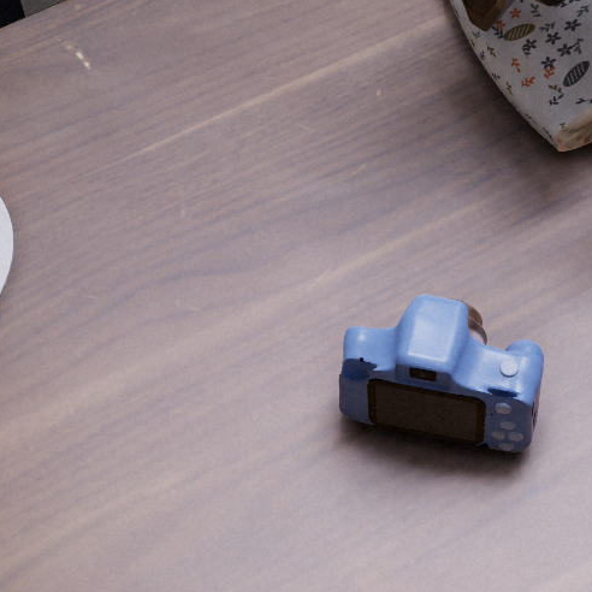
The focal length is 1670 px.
What is the distance between the camera and pixel (12, 129) (inches)? Roughly is fine. Write numbers in words.
=> thirty-two inches
Estimate the true distance between pixel (416, 323) and pixel (12, 129). Measure in inches. Roughly is fine. Write numbers in words.
=> ten inches
depth of pixel (226, 51) relative to pixel (416, 323), how much more
Measure in inches. Roughly is fine. Write numbers in words.
=> six inches
Estimate the camera's range to pixel (60, 75). Measure in inches. Roughly is fine. Write numbers in words.
=> thirty-two inches
Distance of pixel (368, 71) from the lens (inches)? Roughly is fine. Write numbers in words.
=> thirty-two inches
